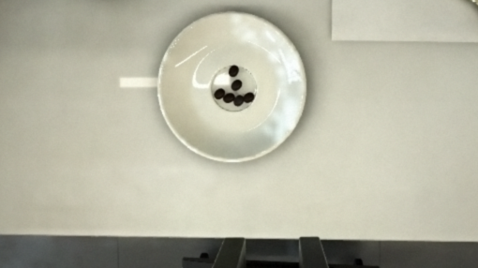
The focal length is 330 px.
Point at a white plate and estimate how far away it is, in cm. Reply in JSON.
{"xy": [192, 107], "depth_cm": 28.2}
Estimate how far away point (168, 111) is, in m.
0.272
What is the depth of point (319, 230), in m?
0.288
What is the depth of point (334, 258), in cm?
116.3
